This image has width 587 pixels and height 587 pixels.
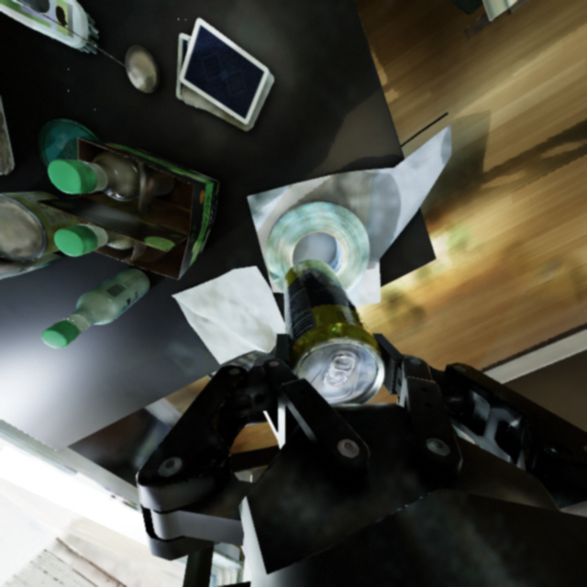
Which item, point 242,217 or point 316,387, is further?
point 242,217

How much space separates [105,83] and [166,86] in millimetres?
73

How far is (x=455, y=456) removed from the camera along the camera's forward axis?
0.215 ft

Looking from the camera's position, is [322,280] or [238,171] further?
[238,171]

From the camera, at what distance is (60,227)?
1.092 feet

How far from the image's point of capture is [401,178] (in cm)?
34.9

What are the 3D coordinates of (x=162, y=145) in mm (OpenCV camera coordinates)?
(-177, -201, 328)

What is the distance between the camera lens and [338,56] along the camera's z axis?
297 millimetres

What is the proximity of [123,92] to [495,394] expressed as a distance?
1.516 feet

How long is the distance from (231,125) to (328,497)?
390 mm

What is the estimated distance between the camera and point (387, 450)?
0.074 m

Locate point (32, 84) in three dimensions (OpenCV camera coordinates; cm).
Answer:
(-31.8, -25.4, 29.5)

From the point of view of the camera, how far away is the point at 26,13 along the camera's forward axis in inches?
9.81

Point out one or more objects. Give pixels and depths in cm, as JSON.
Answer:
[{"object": "white paper napkin", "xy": [240, 295], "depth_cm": 42.7}, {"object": "cardboard bottle box", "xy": [179, 215], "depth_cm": 32.0}]

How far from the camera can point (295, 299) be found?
0.605 feet

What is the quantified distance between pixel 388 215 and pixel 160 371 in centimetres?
51.7

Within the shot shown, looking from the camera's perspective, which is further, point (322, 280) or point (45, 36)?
point (45, 36)

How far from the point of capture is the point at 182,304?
0.430m
